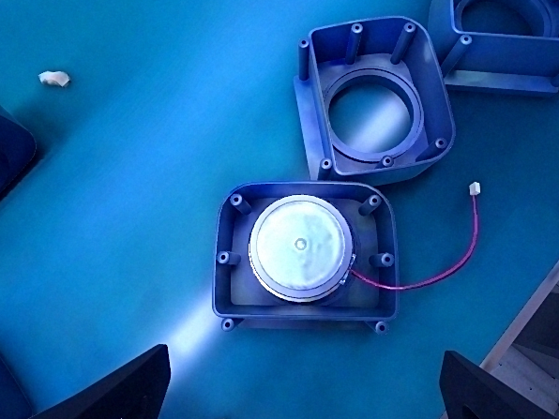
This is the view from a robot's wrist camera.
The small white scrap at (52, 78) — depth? From the lens, the small white scrap at (52, 78) is about 20.0 centimetres away.
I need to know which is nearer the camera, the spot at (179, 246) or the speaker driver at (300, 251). Of the spot at (179, 246) and the speaker driver at (300, 251), the lower depth value goes to the speaker driver at (300, 251).
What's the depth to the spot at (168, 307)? The spot at (168, 307) sits 17.6 centimetres from the camera.
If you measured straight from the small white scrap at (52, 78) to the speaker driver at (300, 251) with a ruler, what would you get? The vector from the small white scrap at (52, 78) to the speaker driver at (300, 251) has a length of 18.7 centimetres.
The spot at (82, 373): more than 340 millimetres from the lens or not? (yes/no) no
